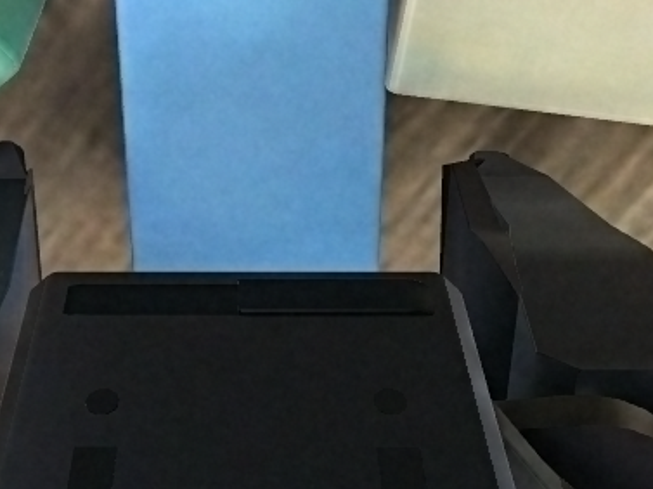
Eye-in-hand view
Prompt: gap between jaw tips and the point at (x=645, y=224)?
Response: ~61 millimeters

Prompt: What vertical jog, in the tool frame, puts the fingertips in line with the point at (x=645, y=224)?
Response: down 12 millimeters

